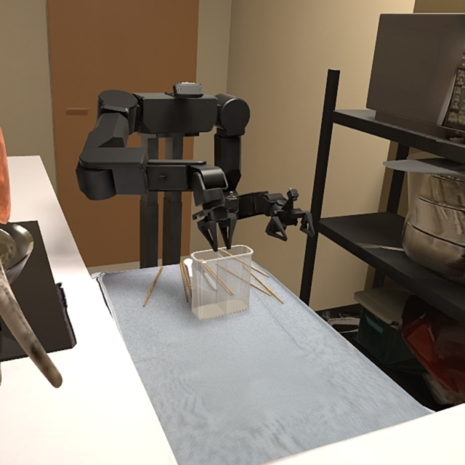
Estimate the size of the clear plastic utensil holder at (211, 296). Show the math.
True size ≈ 17.1 cm
Opposite edges: (221, 247), (223, 315)
Size in pixels = √((223 − 221)² + (315 − 247)²) = 68 px
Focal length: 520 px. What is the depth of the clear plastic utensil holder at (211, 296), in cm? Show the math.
Distance from the camera = focal length × true size / size in pixels = 520 × 17.1 / 68 = 130.8 cm
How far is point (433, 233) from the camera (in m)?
1.443
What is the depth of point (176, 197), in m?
1.931
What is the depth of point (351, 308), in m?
2.096
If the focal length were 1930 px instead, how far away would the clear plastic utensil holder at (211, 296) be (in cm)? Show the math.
Distance from the camera = focal length × true size / size in pixels = 1930 × 17.1 / 68 = 485.3 cm
